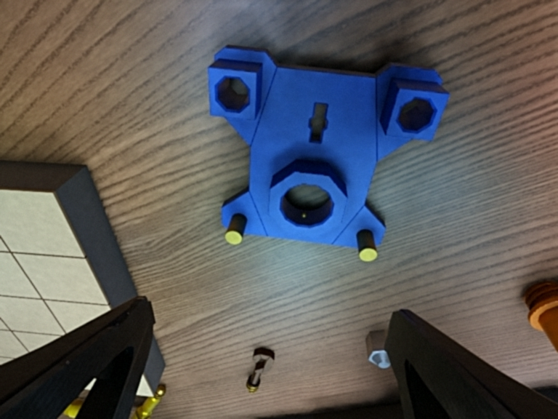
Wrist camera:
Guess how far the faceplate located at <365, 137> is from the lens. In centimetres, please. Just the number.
17.2
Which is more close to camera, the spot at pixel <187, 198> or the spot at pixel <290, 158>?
spot at pixel <290, 158>
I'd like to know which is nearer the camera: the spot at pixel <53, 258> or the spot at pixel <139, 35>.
spot at pixel <139, 35>
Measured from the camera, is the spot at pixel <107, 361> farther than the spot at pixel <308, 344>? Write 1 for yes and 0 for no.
0
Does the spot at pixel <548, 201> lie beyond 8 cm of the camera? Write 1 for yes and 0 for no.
1
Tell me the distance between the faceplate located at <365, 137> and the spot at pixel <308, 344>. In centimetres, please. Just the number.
21.8
